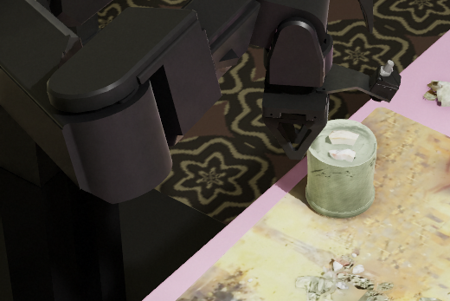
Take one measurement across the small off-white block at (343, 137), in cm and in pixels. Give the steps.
Actual size ≈ 3.2 cm
Edges: (328, 136), (357, 138)
Apparent size = √((357 - 328)² + (138 - 136)²) = 29 px
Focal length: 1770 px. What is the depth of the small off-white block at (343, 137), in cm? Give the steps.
Depth = focal length · actual size / apparent size = 1770 · 3.2 / 29 = 195.3 cm
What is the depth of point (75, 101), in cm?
153.3
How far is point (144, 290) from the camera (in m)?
2.615
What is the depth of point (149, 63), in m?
1.571
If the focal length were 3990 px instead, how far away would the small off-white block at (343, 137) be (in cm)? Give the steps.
Depth = focal length · actual size / apparent size = 3990 · 3.2 / 29 = 440.3 cm
